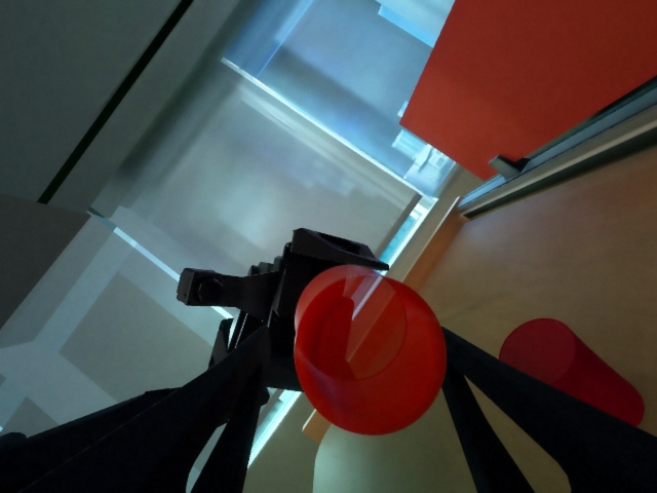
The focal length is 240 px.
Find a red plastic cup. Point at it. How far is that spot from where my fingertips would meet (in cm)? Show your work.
Where the fingertips would meet: at (351, 337), depth ~ 11.1 cm
Red plastic cup: at (386, 385), depth ~ 8.5 cm
Forward = object depth - fingertip depth = 8.5 - 11.1 = -2.6 cm
Right of the fingertips ~ 1.0 cm
Down from the fingertips ~ 0.7 cm
Distance = sqrt(forward**2 + right**2 + down**2) = sqrt((-2.6)**2 + 1.0**2 + 0.7**2) = 2.9 cm
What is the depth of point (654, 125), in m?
0.364
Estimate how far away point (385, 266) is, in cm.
14.1
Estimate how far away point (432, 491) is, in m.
0.335
